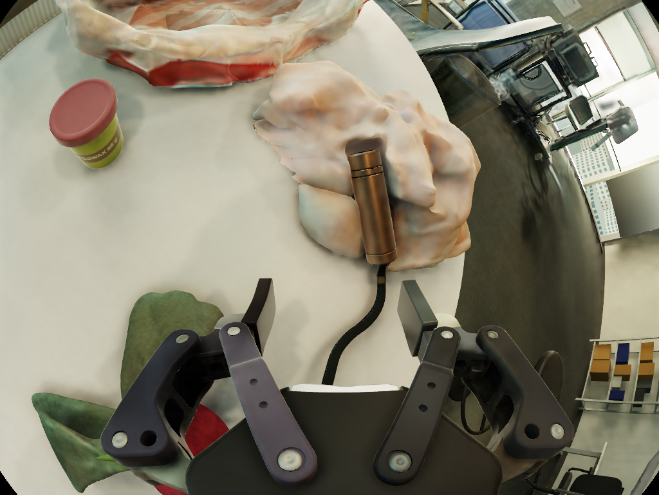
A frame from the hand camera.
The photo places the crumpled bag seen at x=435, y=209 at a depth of 20.5 cm.
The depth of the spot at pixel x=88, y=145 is 11.6 cm.
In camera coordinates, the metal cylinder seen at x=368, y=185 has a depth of 19.2 cm.
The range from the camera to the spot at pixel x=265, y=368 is 7.6 cm.
